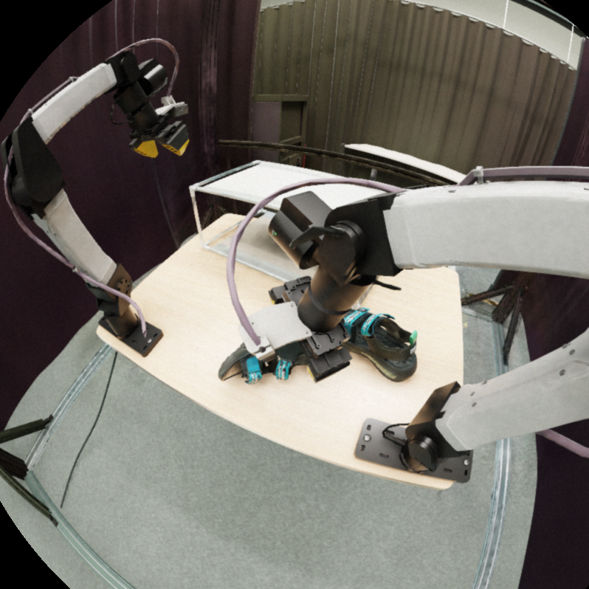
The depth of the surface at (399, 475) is 11.7 in.
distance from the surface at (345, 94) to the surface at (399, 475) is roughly 83.5 in
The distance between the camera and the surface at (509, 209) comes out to 4.0 in.
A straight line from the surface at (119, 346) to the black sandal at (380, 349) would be 21.0 in long.
